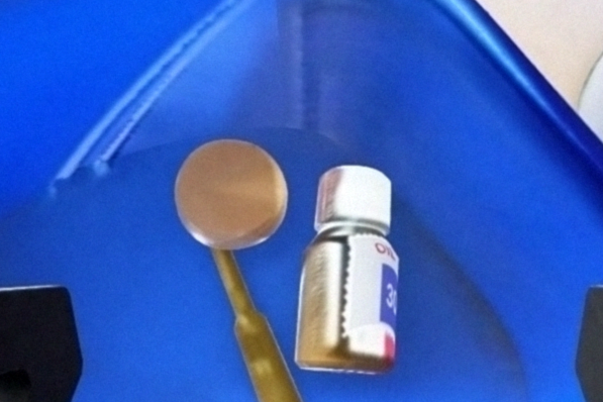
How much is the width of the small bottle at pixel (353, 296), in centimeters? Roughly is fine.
About 3 cm, judging by the image.
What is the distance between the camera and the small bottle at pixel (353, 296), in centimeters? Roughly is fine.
Roughly 20 cm from the viewpoint.
